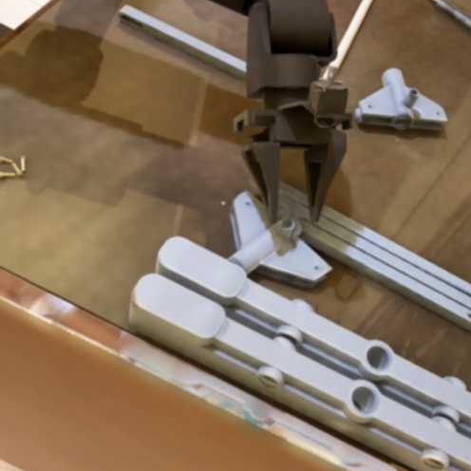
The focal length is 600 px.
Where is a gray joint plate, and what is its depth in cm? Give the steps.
Position in the image: (248, 221)
Edge pixels: (230, 223), (325, 277)
Span in the image = √((325 - 230)² + (277 - 223)²) = 109 px
Real span ≈ 11.3 cm
Depth = focal length · real span / span in the image = 600 · 11.3 / 109 = 62.2 cm
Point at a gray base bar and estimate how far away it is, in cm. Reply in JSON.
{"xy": [442, 448], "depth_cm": 50.5}
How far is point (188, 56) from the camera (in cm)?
72.7
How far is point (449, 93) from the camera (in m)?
0.839
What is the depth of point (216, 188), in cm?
63.6
